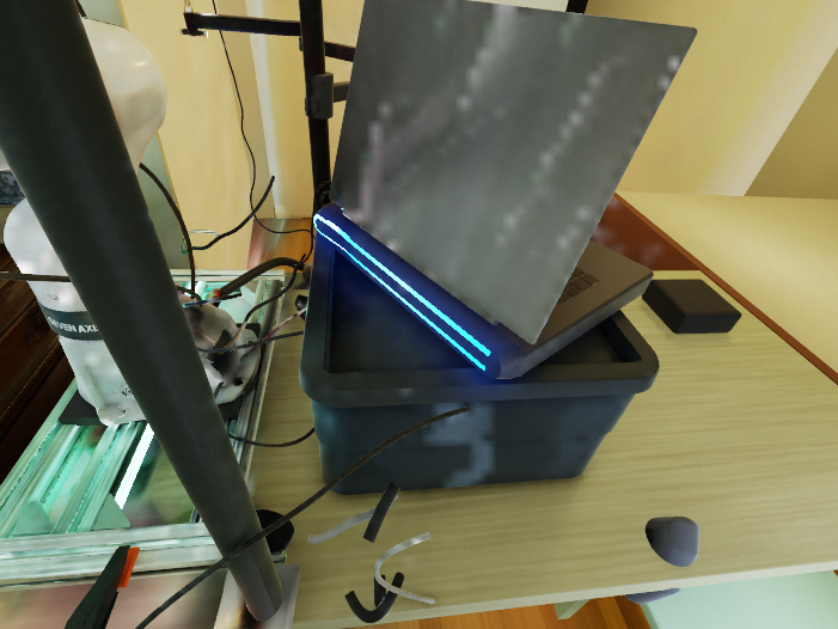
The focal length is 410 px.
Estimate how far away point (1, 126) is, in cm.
10.6
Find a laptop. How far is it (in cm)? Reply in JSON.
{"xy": [531, 168], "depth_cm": 33.0}
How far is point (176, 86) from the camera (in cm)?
120.6
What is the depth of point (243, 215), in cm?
222.1
